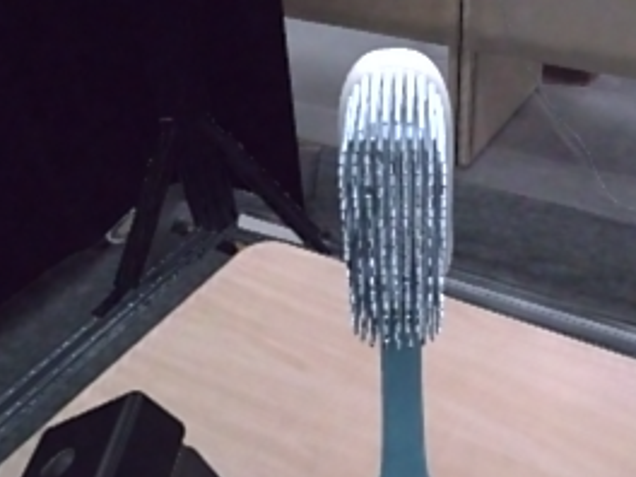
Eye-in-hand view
est. distance pixel (61, 85) to the blue toothbrush at (393, 205) ... 157.7 cm.
the blue toothbrush at (393, 205) observed depth ... 6.1 cm.
pixel (61, 85) distance from lens ... 151.4 cm.
distance camera to pixel (268, 456) ... 41.2 cm.
measured depth of pixel (533, 343) ... 45.8 cm.
